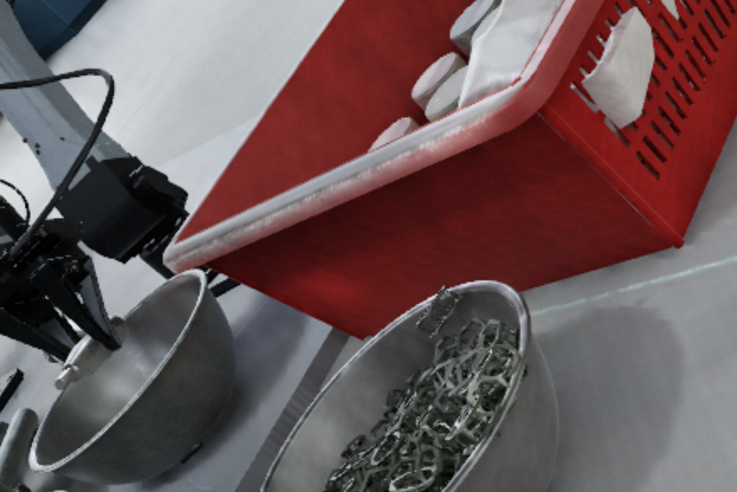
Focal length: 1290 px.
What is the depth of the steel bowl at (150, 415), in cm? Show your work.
Physical span ~ 16.5 cm
Opposite edges: (77, 479), (221, 308)
Span in the image = sqrt((221 - 77)**2 + (479 - 308)**2) = 224 px
Distance from the camera = focal length * physical span / span in the image = 1290 * 16.5 / 224 = 95.0 cm
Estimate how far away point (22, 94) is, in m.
1.154
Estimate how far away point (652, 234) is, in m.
0.725
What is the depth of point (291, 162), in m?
0.958
